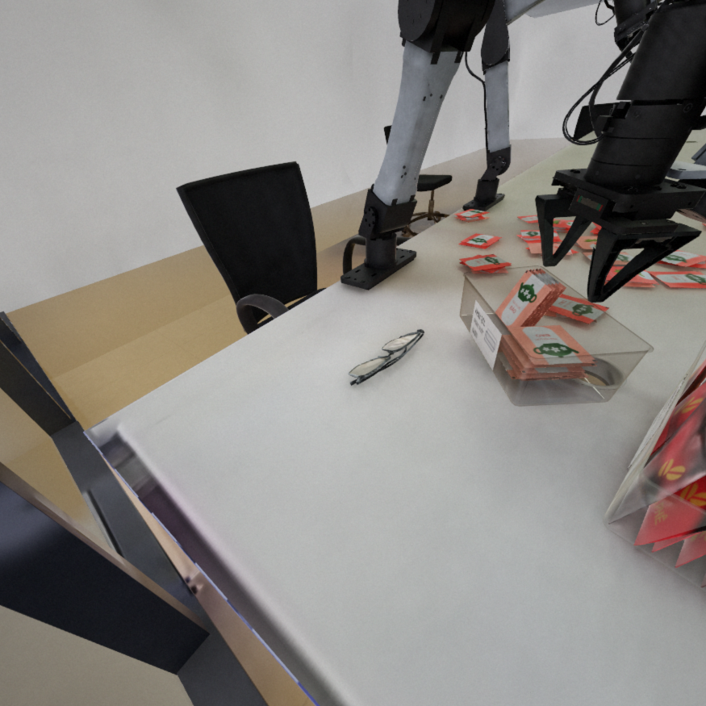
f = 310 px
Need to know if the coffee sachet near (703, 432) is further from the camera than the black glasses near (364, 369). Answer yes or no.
No
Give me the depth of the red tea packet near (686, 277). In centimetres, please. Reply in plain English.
In camera coordinates, the red tea packet near (686, 277) has a depth of 56.5 cm.
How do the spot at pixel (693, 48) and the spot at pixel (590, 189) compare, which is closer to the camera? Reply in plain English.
In the comparison between the spot at pixel (693, 48) and the spot at pixel (590, 189), the closer to the camera is the spot at pixel (693, 48).
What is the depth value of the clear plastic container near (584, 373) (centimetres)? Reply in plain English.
From where the picture was taken, the clear plastic container near (584, 373) is about 32.3 cm away.
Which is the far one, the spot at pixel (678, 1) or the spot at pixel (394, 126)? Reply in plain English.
Comparing the spot at pixel (394, 126) and the spot at pixel (678, 1), the more distant object is the spot at pixel (394, 126).
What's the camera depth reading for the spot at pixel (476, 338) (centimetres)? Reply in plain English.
From where the picture was taken, the spot at pixel (476, 338) is about 43.8 cm away.
